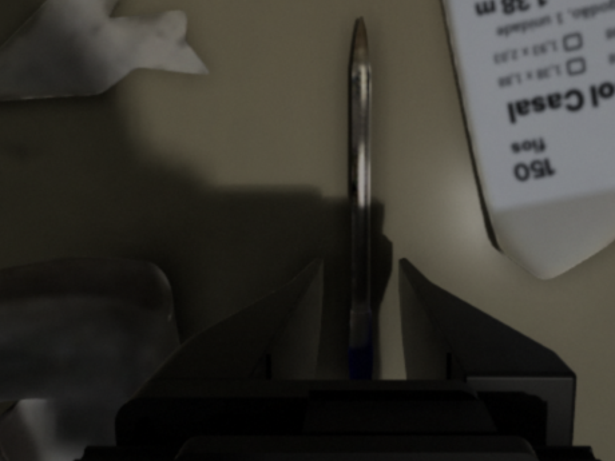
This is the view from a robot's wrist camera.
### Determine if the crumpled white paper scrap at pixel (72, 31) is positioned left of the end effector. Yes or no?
Yes.

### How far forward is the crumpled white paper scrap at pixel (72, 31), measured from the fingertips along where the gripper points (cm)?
0.6 cm.

